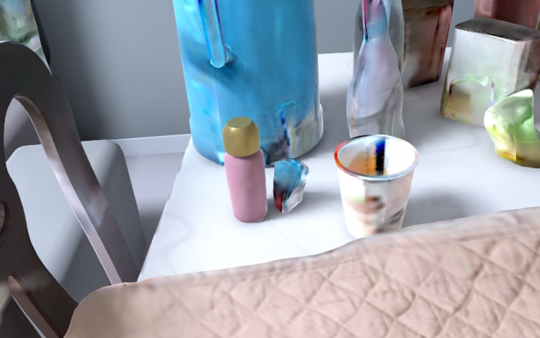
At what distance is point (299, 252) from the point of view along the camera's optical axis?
49.9 cm

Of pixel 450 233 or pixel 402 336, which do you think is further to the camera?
pixel 450 233

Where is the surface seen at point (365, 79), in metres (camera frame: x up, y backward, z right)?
(0.096, -0.582, 0.103)

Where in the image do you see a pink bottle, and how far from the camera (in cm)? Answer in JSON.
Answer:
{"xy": [245, 186], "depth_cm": 51.4}

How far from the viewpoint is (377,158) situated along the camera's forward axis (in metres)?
0.518

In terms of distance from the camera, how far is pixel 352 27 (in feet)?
6.439

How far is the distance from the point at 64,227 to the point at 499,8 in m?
0.944

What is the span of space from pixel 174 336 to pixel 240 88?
27.1 centimetres

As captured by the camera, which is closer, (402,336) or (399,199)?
(402,336)

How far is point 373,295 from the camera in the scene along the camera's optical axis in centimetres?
42.6

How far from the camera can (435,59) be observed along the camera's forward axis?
2.504 ft

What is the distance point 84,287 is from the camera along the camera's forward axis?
1158mm

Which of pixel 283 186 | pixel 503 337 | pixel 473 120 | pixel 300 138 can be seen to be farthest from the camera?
pixel 473 120

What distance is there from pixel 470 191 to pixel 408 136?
0.126 meters

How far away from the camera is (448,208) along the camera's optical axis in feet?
1.762

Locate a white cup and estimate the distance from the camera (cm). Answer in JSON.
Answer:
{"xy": [366, 158], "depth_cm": 51.9}

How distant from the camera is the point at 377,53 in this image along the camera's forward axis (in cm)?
57.7

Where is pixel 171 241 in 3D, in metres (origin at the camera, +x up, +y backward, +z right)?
(-0.070, -0.527, -0.096)

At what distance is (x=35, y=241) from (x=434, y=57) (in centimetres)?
87.1
